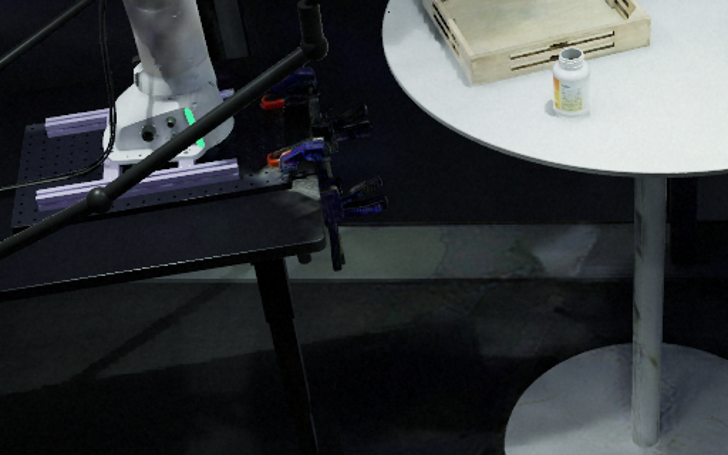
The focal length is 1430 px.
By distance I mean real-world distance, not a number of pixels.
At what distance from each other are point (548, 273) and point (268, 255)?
1.451 m

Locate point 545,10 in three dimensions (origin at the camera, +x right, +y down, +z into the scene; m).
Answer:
(0.307, -0.367, 2.430)

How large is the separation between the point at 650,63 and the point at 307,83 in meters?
0.591

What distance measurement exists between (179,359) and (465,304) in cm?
70.8

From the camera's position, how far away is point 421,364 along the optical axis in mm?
3357

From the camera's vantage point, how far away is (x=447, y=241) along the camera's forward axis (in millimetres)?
3686

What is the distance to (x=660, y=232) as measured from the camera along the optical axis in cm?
267.9

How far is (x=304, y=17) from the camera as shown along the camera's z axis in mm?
1858

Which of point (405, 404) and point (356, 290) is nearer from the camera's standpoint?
point (405, 404)

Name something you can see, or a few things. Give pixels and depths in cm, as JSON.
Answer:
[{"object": "white bottle", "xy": [572, 107], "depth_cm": 216.6}]

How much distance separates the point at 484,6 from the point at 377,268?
1.282m

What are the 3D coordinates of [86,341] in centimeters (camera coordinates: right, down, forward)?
(-69.5, 28.6, 358.5)

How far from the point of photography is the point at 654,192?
8.578 ft

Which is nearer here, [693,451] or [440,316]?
[693,451]

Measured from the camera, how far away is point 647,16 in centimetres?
228.5

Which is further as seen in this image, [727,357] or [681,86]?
[727,357]

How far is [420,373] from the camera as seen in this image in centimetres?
333.5

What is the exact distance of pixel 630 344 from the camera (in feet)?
10.810
